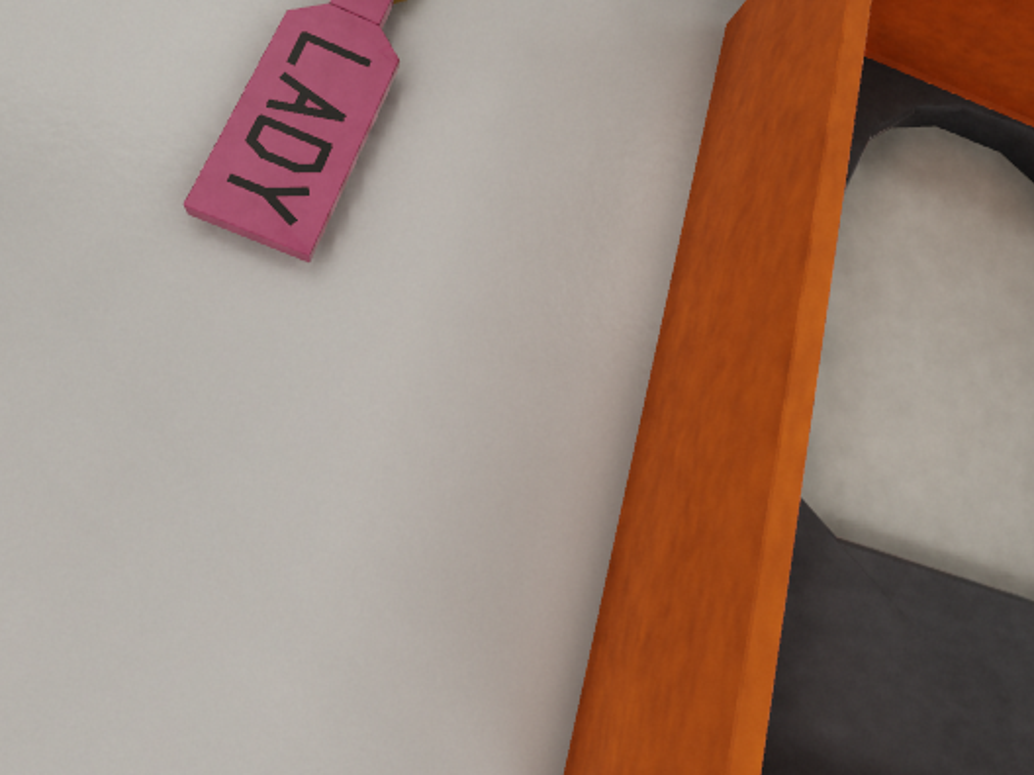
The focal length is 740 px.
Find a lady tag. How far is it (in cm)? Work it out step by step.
Location: (298, 143)
Edges: (259, 60), (377, 115)
Apparent size = √((377 - 259)² + (115 - 60)²) = 130 px
Physical size ≈ 2.2 cm
Depth = focal length × physical size / apparent size = 740 × 2.2 / 130 = 12.5 cm
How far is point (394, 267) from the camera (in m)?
0.131
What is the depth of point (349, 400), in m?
0.124
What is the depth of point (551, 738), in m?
0.117
